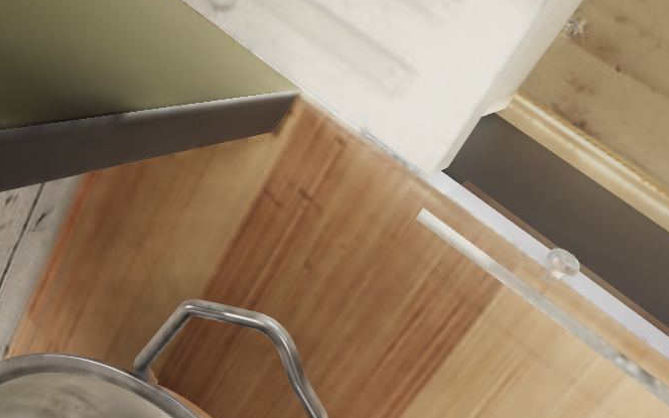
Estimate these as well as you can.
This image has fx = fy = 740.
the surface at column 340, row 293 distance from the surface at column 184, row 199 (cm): 4.9
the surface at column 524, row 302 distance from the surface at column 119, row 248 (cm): 11.2
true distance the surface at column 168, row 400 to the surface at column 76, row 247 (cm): 9.4
